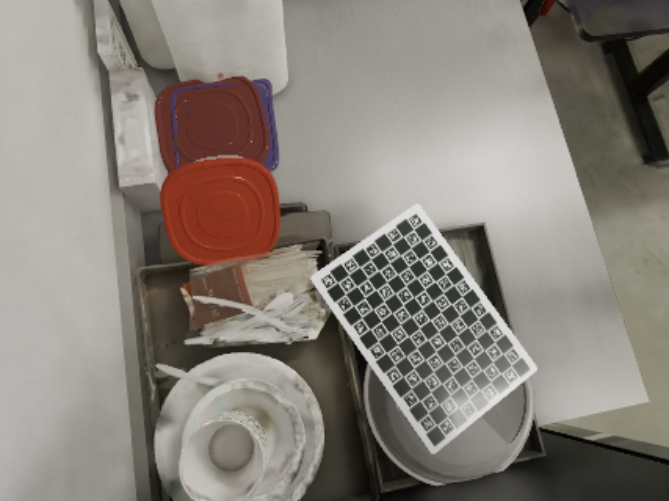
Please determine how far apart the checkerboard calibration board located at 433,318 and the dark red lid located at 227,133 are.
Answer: approximately 42.2 centimetres
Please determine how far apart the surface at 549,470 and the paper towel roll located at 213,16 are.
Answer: approximately 77.3 centimetres
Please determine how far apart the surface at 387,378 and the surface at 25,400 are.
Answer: approximately 45.1 centimetres
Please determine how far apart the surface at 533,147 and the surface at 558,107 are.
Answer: approximately 128.4 centimetres
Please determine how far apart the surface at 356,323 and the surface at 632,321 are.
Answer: approximately 156.6 centimetres
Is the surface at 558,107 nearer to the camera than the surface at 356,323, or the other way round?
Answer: the surface at 356,323
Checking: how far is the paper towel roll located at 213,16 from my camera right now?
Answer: approximately 64.7 centimetres
